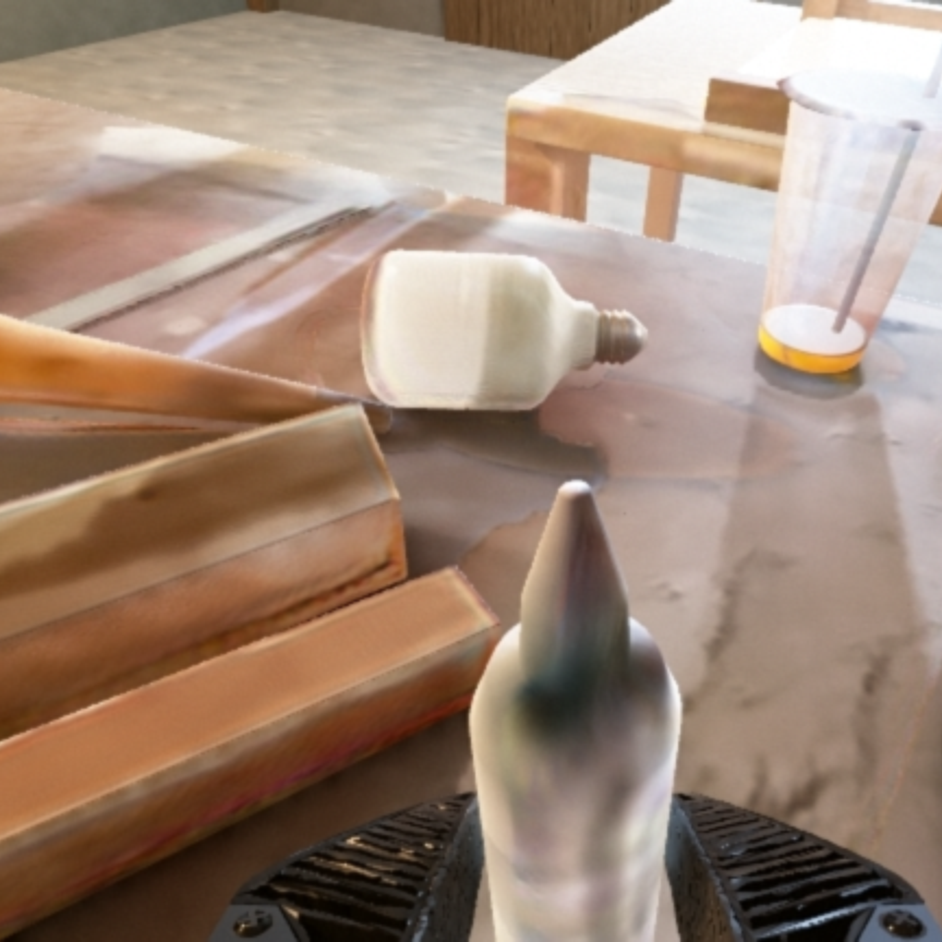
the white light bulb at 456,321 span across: 7.1 cm
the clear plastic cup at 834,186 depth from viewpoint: 40.0 cm
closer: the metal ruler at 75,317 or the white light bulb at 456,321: The white light bulb
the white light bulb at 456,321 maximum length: 13.3 cm
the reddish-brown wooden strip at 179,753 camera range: 21.7 cm
